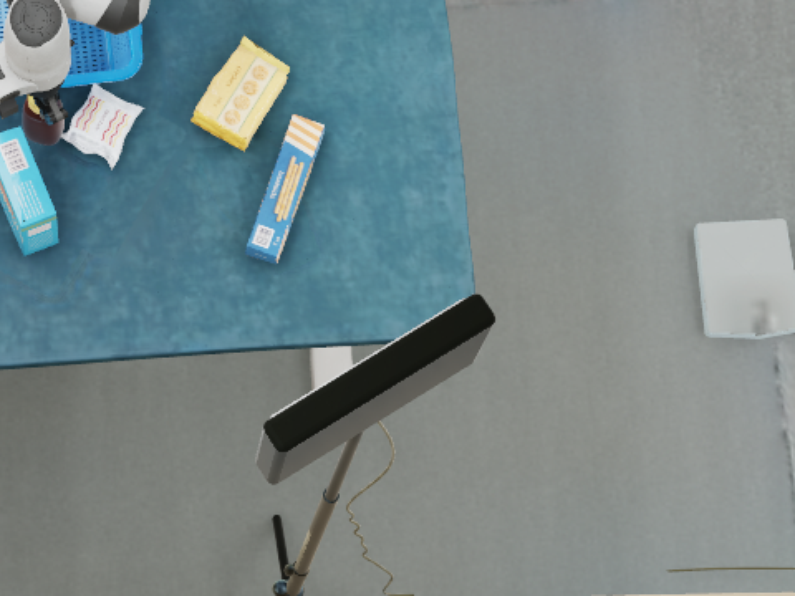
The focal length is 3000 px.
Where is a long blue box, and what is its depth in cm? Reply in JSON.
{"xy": [293, 163], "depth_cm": 441.2}
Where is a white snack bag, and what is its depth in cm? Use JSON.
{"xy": [103, 113], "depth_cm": 442.6}
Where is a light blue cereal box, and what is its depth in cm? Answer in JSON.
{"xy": [22, 206], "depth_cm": 425.3}
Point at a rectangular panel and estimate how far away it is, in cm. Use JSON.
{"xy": [380, 374], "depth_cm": 320.5}
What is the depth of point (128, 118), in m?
4.433
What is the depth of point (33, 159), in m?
4.271
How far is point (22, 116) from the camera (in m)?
4.317
